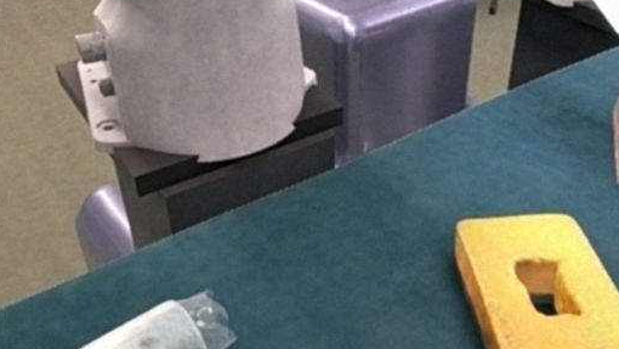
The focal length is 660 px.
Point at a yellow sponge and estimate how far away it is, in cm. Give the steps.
Position in the image: (596, 316)
Endpoints: (479, 333), (613, 286)
Span in pixels = sqrt((613 - 479)**2 + (333 - 286)**2) = 142 px
Real span ~ 7.3 cm
Distance from the camera = focal length * real span / span in pixels = 660 * 7.3 / 142 = 33.9 cm
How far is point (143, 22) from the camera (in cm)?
43.2
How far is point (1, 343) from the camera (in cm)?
34.8
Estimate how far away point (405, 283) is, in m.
0.38
